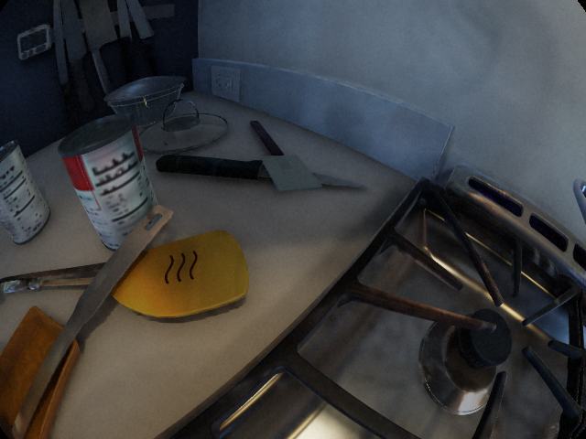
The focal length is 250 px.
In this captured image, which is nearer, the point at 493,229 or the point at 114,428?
the point at 114,428

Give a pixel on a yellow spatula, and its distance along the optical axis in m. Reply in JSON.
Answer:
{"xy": [203, 272], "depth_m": 0.170}

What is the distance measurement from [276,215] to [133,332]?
17.9 cm

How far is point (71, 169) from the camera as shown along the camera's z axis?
135 millimetres

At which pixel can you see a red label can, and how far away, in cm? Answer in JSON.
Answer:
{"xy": [99, 177], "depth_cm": 14.8}

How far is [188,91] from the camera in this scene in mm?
617

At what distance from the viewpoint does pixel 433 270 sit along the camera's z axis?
0.17 m

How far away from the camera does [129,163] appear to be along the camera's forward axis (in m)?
0.17

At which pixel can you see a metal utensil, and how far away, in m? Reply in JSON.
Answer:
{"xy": [101, 280], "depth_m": 0.149}

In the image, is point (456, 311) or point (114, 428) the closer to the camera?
point (114, 428)

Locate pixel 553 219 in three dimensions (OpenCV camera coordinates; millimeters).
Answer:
(344, 1, 196)

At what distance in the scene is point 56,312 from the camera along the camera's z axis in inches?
5.52

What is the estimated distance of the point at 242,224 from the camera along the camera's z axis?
24.6 centimetres

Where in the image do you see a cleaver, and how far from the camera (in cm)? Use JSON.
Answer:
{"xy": [103, 30], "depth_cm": 32.6}

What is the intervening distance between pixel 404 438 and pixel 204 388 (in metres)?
0.13

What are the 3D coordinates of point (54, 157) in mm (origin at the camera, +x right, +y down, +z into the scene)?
(-492, -127, 330)

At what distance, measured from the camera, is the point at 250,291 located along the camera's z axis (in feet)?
0.63

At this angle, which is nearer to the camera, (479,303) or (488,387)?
(488,387)

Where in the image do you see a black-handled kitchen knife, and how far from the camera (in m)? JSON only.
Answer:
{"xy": [234, 165], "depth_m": 0.294}

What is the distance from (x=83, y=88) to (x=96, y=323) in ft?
1.80

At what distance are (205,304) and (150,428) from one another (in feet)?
0.33

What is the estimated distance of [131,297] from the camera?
15.0 centimetres

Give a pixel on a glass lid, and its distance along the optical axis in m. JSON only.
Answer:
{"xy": [166, 143], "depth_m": 0.341}
